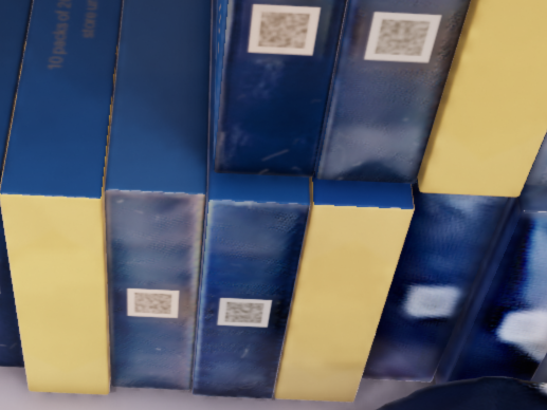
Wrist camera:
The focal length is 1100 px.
The camera depth at pixel <444, 116> is 10.6 inches.
The z-distance from the camera to pixel <16, 152> is 11.3 inches.
Measured point to point, pixel <16, 152> and pixel <77, 349> are 3.0 inches apart.
The estimated distance from pixel <250, 48> to pixel <301, 114> is 1.0 inches.
By my estimate, pixel <471, 332> is 13.1 inches from the camera.
Along the optical axis, pixel <77, 349> is offset behind pixel <301, 114> by 2.4 inches.
